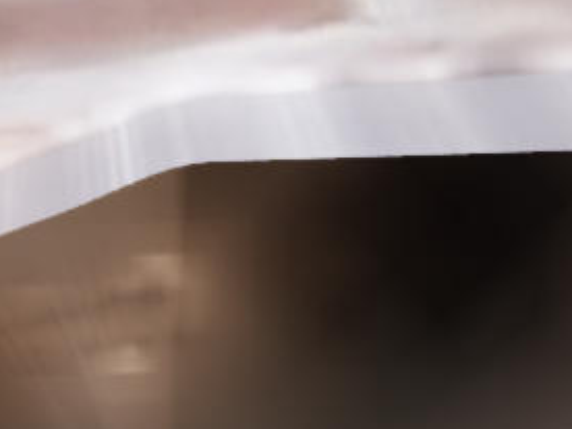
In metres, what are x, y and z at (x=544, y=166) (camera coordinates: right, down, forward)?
(0.065, -0.012, 0.570)

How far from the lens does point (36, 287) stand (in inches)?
22.29

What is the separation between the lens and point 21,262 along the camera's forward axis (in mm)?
564

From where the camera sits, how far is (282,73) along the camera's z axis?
622 millimetres

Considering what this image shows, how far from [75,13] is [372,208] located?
0.099 meters

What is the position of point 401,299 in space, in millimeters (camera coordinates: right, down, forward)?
(29, 22, 577)

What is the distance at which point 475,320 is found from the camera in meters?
0.581

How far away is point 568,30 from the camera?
64.3 cm

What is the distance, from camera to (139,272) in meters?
0.568

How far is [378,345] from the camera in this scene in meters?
0.581

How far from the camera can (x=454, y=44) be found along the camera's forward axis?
0.635m

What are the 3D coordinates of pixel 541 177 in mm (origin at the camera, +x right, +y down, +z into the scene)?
(64, -9, 571)

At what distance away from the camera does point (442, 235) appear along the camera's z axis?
1.880ft
